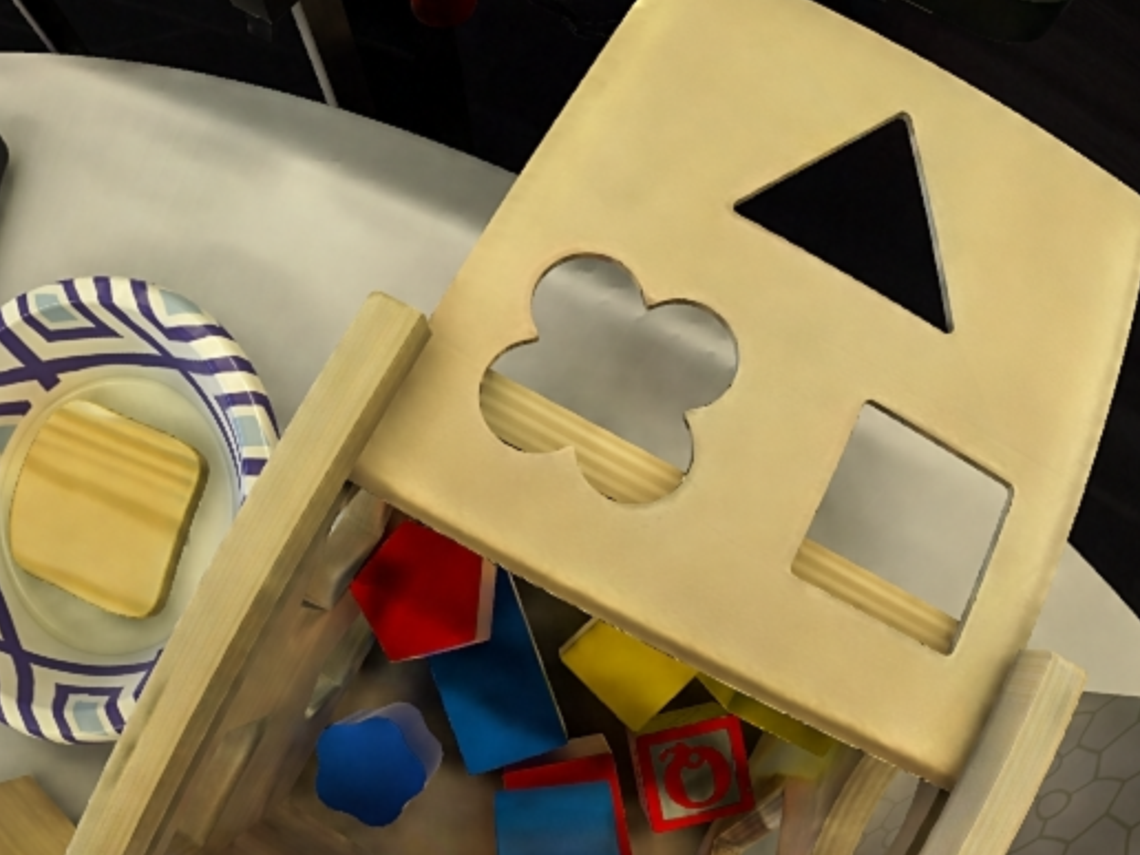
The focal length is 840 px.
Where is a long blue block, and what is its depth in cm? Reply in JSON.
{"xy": [480, 681], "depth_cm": 22.0}
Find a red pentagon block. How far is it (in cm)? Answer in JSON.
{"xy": [436, 590], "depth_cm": 18.0}
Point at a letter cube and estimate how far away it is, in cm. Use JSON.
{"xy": [708, 774], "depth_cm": 21.4}
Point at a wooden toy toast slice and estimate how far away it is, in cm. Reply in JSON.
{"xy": [65, 520], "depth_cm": 25.9}
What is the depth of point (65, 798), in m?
0.249
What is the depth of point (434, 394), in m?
0.143
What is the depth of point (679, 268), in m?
0.146
